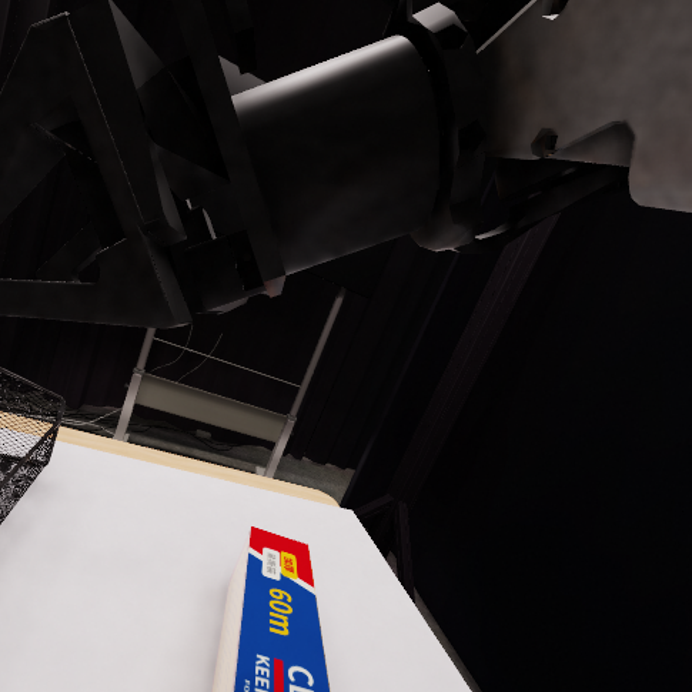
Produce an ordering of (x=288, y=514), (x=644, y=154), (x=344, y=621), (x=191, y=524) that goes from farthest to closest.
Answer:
1. (x=288, y=514)
2. (x=191, y=524)
3. (x=344, y=621)
4. (x=644, y=154)

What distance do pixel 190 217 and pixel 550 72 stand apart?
0.419 feet

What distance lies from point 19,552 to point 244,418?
5.029 ft

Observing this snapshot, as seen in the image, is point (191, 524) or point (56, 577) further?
point (191, 524)

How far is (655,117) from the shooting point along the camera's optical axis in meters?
0.102

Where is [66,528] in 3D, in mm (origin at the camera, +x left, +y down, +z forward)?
(222, 145, 232)

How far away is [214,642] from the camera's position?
0.205m

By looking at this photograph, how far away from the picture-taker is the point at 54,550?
0.210 m

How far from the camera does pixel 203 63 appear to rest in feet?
0.267

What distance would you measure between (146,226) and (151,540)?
0.960ft

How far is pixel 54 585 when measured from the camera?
0.186 meters

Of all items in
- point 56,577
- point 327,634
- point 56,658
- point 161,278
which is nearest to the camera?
point 161,278

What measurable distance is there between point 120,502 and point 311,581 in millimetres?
195

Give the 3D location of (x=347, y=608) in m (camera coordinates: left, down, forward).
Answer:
(0.003, 0.234, 0.297)

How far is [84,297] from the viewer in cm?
8.3

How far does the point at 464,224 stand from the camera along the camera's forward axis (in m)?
0.132

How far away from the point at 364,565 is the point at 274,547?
0.545 feet

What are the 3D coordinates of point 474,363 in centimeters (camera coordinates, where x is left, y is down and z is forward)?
(-40.0, 8.3, 135.4)

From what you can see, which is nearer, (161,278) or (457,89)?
(161,278)

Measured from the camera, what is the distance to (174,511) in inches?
12.33

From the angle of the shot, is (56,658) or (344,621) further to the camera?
(344,621)

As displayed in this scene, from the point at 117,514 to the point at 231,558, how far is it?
0.110 m

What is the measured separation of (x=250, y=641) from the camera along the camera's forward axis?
0.165m
